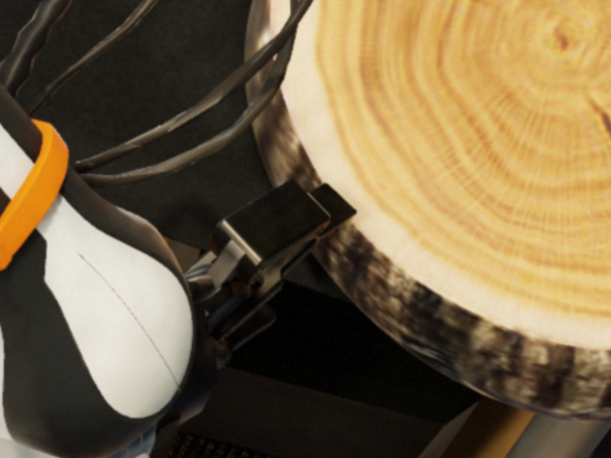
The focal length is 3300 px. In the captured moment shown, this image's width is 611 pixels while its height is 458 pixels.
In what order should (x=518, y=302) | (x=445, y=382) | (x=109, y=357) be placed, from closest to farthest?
(x=109, y=357) → (x=518, y=302) → (x=445, y=382)

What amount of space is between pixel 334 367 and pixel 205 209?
0.364m

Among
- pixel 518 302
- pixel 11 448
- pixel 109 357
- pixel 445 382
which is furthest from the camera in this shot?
pixel 445 382

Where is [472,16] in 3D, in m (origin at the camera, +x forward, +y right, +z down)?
(1.691, 0.086, -0.109)

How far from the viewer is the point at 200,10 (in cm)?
173.7

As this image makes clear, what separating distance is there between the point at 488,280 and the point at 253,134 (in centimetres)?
16.7

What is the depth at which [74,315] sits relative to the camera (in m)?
1.271

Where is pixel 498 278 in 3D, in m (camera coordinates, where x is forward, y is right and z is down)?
(1.617, 0.095, 0.024)

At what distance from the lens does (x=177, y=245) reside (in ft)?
7.262

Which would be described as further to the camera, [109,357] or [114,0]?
[114,0]

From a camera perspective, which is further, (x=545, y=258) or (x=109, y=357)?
(x=545, y=258)

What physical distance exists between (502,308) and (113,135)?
22.7 centimetres

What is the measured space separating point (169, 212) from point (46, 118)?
3.10 inches

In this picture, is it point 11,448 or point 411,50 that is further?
point 411,50

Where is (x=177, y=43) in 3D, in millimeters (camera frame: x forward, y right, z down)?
(1724, -67, -97)

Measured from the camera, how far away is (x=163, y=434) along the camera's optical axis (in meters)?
1.481

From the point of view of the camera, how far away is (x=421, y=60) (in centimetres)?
166.4

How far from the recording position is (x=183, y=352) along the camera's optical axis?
4.317 feet

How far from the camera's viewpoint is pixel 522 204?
1.634 m

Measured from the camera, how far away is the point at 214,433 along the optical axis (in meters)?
2.110

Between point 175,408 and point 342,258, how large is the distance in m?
0.190

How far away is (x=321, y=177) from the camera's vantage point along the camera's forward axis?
163.5 cm
